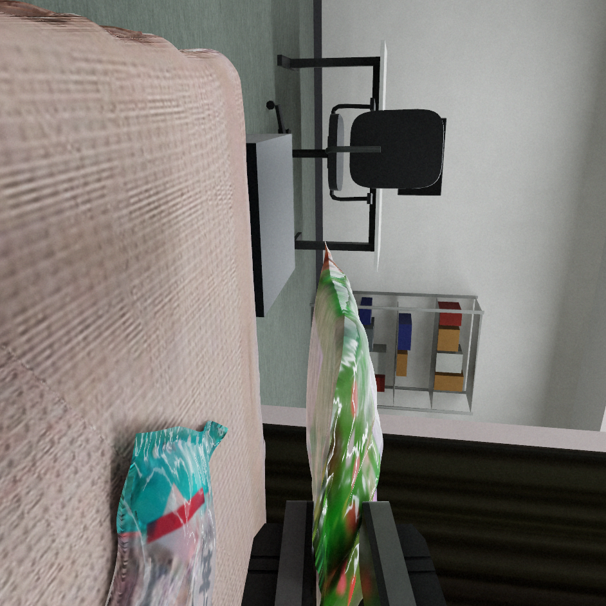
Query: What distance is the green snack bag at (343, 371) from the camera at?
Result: 10.7cm.
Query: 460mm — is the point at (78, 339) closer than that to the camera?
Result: Yes.
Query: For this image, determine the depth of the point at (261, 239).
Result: 123.2cm.
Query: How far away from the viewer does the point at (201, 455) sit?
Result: 36.2cm.
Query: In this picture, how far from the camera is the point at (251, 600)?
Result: 10.3cm.
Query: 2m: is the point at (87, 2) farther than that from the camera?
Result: No.
